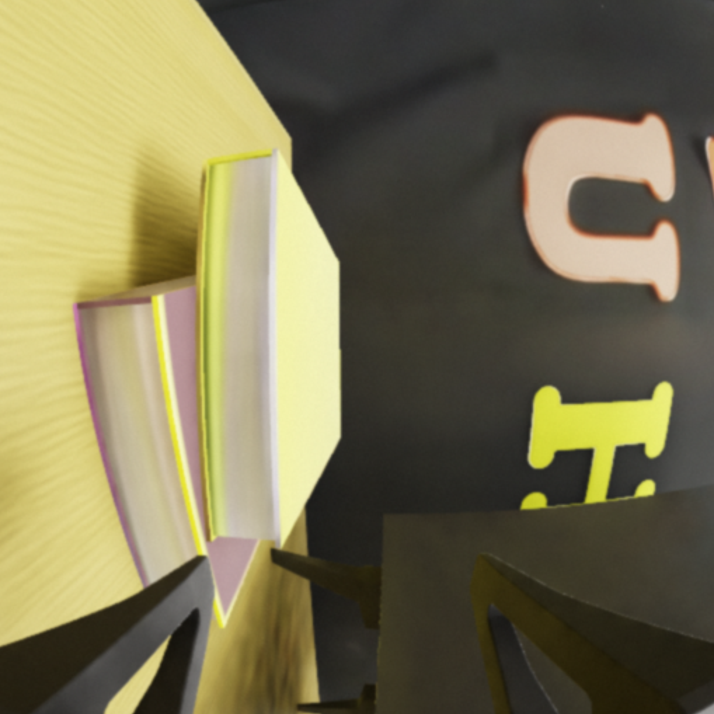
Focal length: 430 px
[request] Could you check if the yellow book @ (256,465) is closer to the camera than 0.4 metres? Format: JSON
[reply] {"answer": true}
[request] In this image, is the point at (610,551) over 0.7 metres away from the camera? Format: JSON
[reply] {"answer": false}
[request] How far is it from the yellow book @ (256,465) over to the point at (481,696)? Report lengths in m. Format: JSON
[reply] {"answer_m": 0.232}
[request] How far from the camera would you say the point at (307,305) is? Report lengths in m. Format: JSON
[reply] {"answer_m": 0.242}
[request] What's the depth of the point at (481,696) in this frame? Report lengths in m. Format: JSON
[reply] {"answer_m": 0.220}
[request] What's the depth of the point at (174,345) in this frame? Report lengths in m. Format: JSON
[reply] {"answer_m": 0.151}
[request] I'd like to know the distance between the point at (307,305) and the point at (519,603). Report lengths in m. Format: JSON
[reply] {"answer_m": 0.195}
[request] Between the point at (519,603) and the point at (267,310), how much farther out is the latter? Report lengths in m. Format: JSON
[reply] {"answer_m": 0.094}
